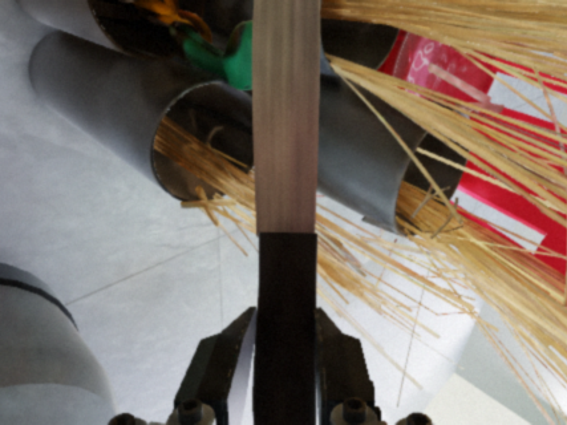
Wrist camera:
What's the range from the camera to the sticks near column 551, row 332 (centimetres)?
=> about 26.4 centimetres
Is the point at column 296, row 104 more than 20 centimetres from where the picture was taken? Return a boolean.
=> false
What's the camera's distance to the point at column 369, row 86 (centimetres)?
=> about 29.3 centimetres
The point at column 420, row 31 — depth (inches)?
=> about 11.4 inches
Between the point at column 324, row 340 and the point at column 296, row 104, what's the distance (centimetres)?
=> about 8.7 centimetres
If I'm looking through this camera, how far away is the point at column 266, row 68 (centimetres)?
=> about 15.8 centimetres
